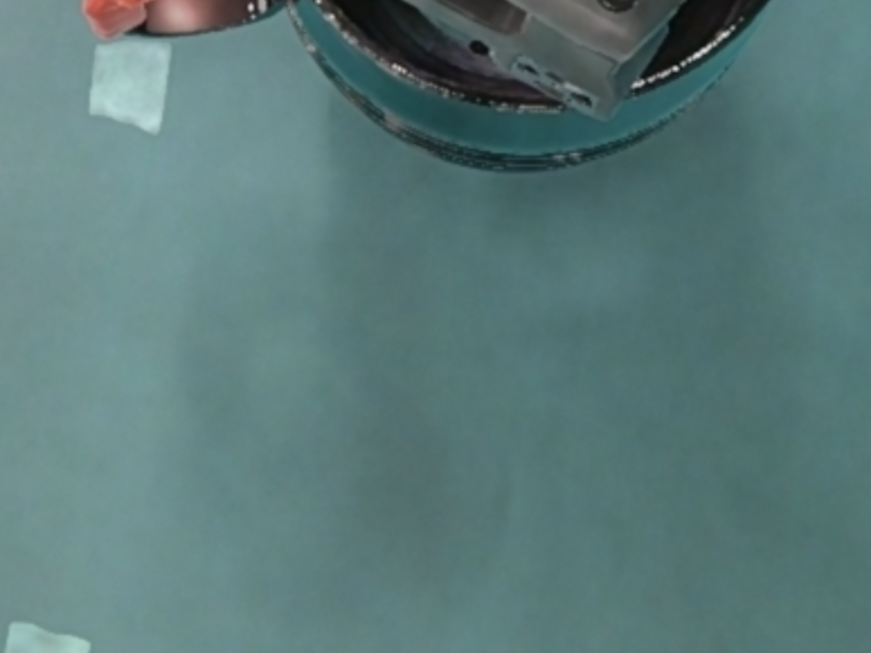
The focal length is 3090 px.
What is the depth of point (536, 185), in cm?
48.1
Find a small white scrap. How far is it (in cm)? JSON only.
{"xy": [136, 66], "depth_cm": 48.8}
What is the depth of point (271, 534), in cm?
46.9
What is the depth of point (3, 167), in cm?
48.5
